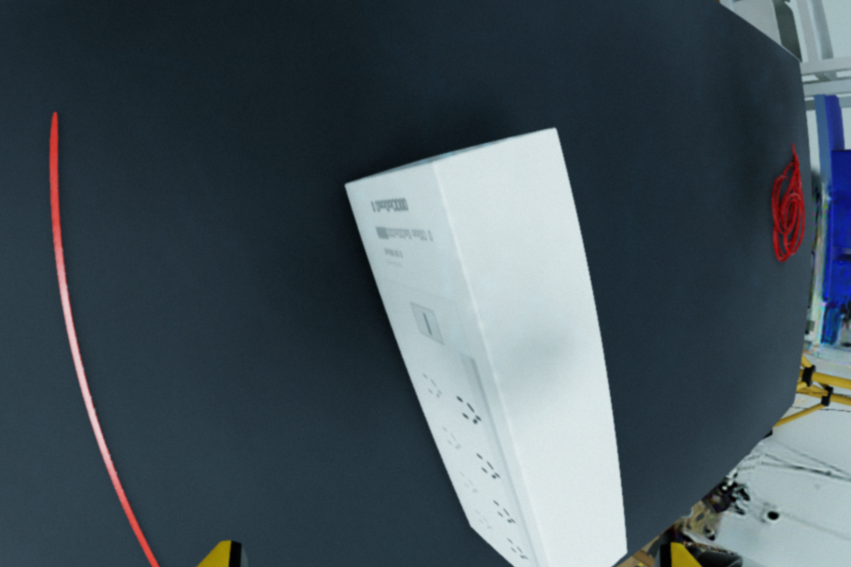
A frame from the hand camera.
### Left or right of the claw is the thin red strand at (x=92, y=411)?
Left.

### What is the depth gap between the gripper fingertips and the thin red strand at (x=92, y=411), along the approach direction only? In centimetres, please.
6.8 centimetres.

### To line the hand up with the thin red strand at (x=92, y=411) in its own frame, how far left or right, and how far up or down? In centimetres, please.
Left by 20.3 centimetres and down by 1.0 centimetres.

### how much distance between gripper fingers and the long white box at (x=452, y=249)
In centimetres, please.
10.4 centimetres.

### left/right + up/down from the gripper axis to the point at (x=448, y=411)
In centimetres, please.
Left by 0.4 centimetres and down by 1.7 centimetres.

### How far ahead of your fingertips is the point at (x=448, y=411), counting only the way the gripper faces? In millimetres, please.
127 millimetres.

